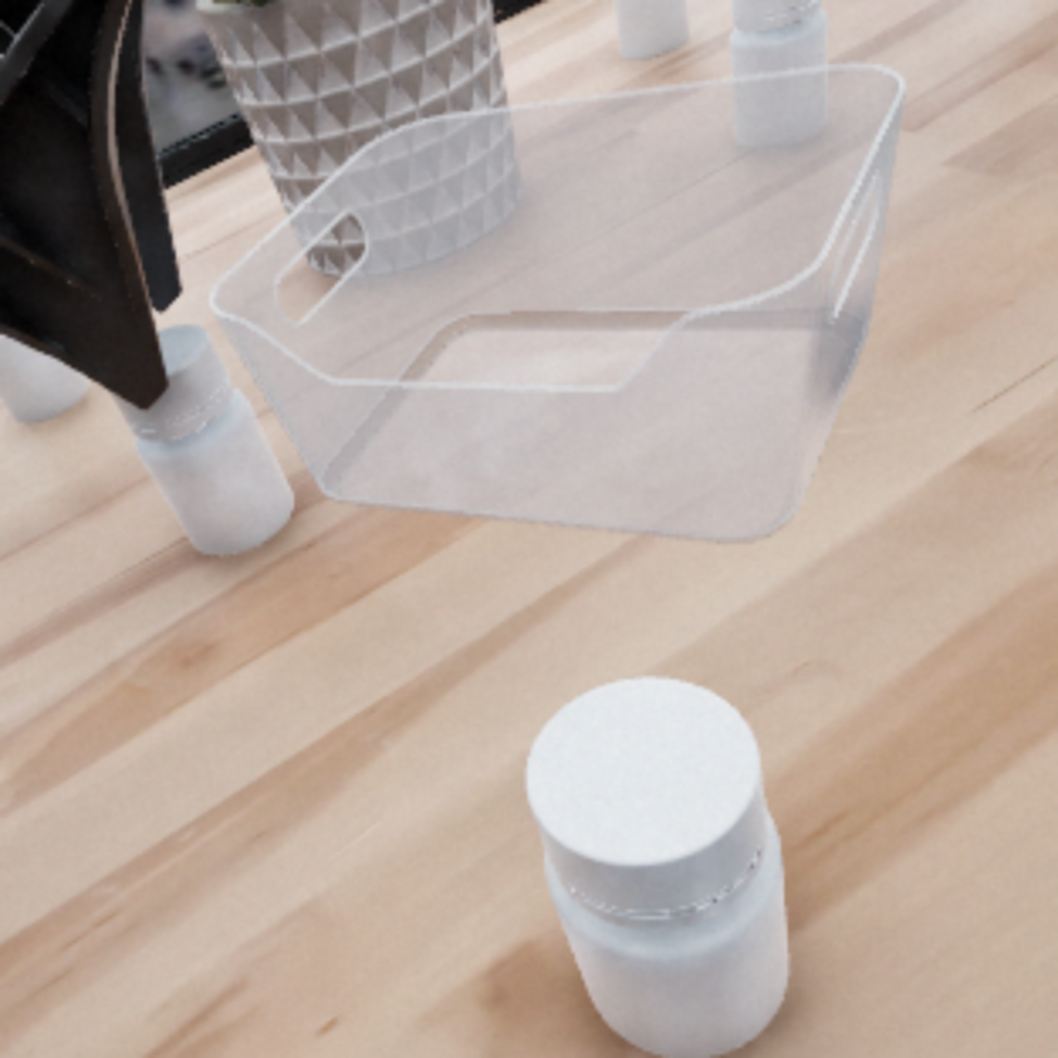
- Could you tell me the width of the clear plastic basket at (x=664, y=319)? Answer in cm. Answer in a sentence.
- The clear plastic basket at (x=664, y=319) has a width of 20.2 cm.
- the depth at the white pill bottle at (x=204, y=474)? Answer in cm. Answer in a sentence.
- The z-distance from the camera to the white pill bottle at (x=204, y=474) is 33.4 cm.
